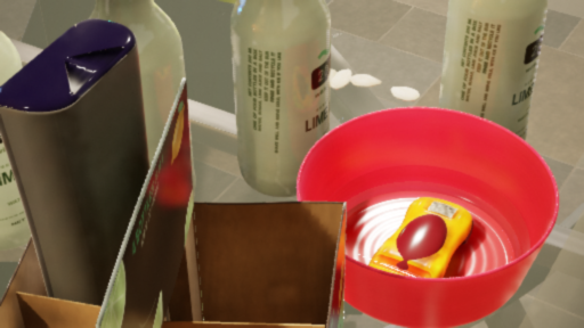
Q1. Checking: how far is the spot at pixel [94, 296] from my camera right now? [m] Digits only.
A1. 0.354

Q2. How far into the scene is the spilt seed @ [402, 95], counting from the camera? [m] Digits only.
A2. 0.615

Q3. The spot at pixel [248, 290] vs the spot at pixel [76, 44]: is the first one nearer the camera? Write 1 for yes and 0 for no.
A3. 0

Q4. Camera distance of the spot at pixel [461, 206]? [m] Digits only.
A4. 0.525

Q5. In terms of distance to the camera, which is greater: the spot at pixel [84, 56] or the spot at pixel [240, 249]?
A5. spot at pixel [240, 249]

